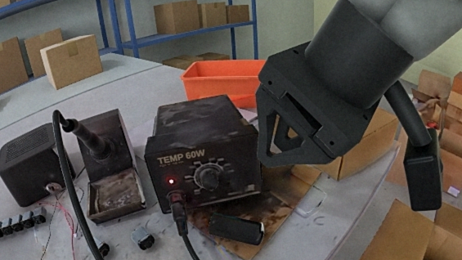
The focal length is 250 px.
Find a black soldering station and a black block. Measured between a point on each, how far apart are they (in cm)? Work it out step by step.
Black soldering station: at (204, 131), depth ≈ 25.7 cm
Black block: at (245, 226), depth ≈ 23.3 cm
Difference across the image ≈ 10.3 cm
Depth difference = 25.7 - 23.3 = 2.4 cm
Straight-line distance = √(difference across the image² + depth difference²) = √(10.3² + 2.4²) = 10.6 cm
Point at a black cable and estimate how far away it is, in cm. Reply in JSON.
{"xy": [95, 252], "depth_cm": 13.1}
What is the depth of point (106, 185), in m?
0.318
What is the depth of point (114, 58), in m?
1.173
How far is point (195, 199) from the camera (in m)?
0.263
